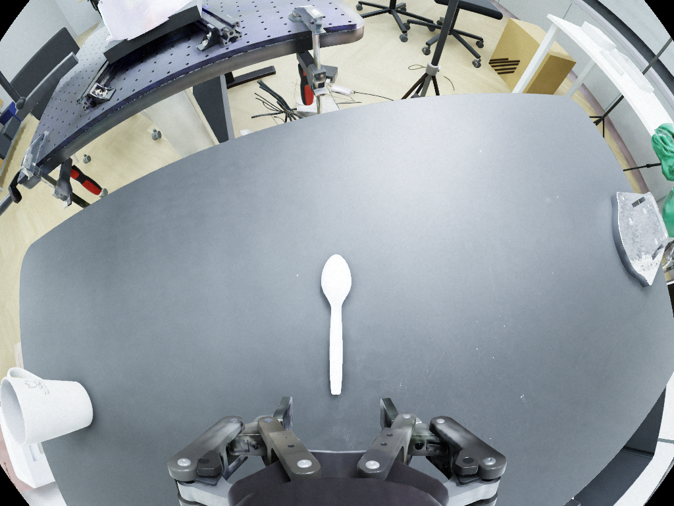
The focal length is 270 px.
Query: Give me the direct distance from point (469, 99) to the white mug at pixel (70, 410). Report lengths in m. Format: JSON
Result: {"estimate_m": 0.746}
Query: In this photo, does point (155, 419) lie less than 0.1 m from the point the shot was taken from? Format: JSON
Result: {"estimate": false}
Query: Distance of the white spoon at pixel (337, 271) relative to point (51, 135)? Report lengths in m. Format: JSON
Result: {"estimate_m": 0.552}
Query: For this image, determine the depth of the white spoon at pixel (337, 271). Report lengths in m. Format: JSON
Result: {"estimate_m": 0.276}
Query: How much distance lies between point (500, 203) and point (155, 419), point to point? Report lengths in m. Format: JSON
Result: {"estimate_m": 0.515}
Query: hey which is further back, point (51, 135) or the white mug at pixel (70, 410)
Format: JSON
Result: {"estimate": "point (51, 135)"}
